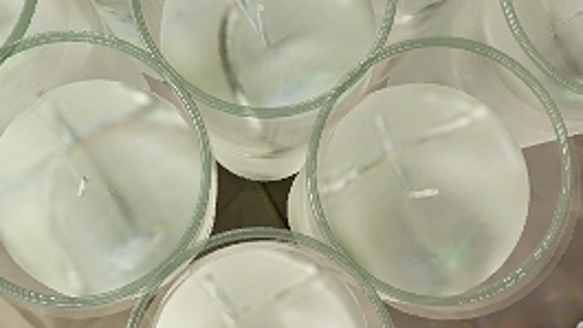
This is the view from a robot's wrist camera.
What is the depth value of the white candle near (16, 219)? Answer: roughly 5.9 inches
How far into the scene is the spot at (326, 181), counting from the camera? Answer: roughly 6.1 inches
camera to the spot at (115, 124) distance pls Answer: roughly 6.3 inches
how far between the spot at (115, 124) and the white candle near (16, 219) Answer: roughly 1.8 inches
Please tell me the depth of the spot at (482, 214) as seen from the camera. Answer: roughly 6.4 inches
